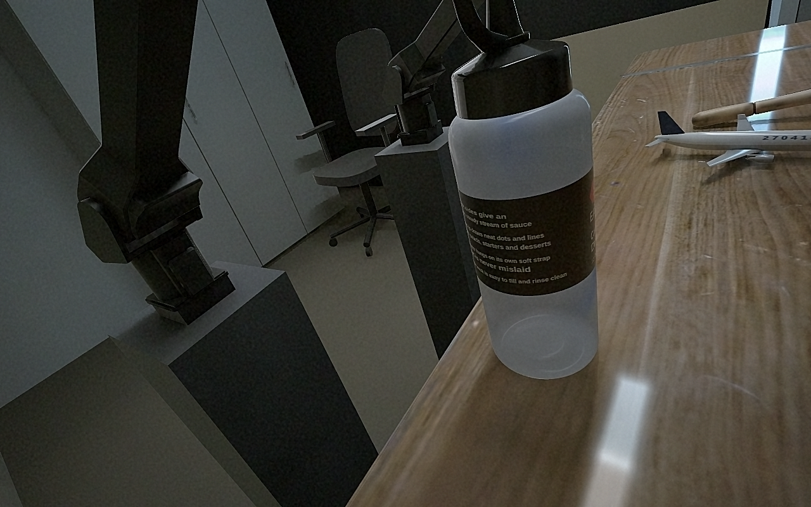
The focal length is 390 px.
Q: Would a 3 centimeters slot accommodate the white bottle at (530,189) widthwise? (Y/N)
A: N
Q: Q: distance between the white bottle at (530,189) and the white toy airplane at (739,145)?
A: about 33.4 centimeters
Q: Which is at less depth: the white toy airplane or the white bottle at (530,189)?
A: the white bottle
